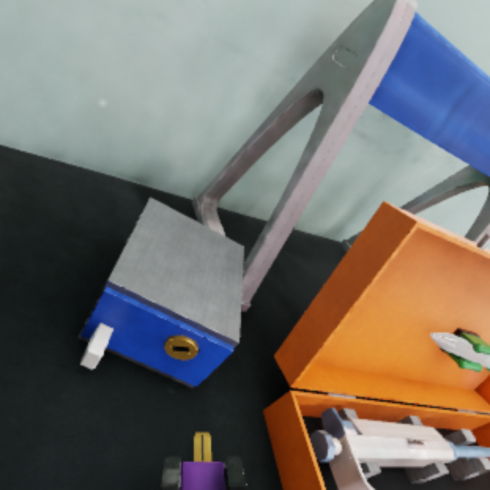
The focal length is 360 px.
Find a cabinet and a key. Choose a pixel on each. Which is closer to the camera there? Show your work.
Cabinet: pixel (166, 315), depth ≈ 22.1 cm
Key: pixel (197, 479), depth ≈ 17.1 cm
Comparison: 17.1 < 22.1
Answer: key
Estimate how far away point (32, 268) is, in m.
0.273
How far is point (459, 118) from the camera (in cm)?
32.3
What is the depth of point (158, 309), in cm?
22.1
